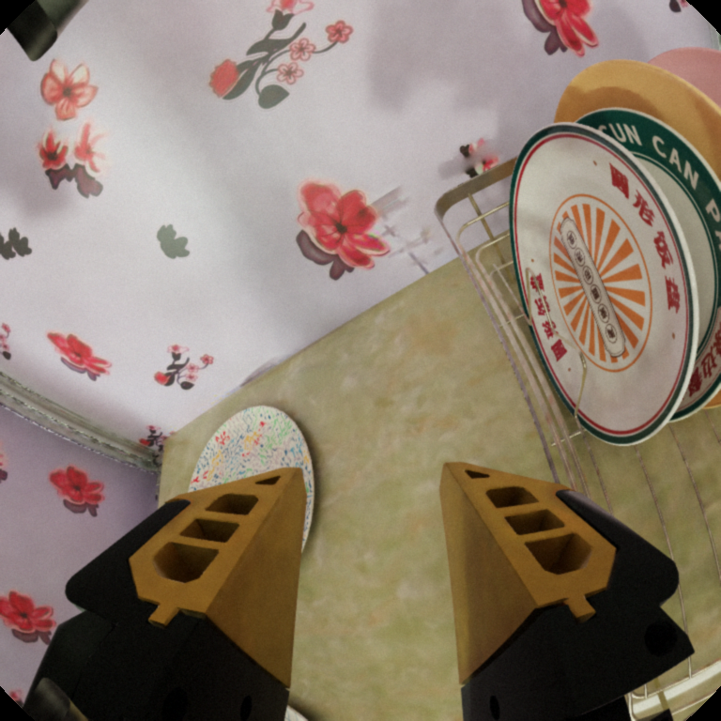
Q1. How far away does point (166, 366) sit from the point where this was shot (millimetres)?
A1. Roughly 425 mm from the viewpoint.

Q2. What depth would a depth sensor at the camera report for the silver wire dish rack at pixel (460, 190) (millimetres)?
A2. Estimated at 240 mm.

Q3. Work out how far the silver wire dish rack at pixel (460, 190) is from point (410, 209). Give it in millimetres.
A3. Approximately 77 mm.

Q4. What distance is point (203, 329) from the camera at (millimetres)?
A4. 387 mm, roughly.

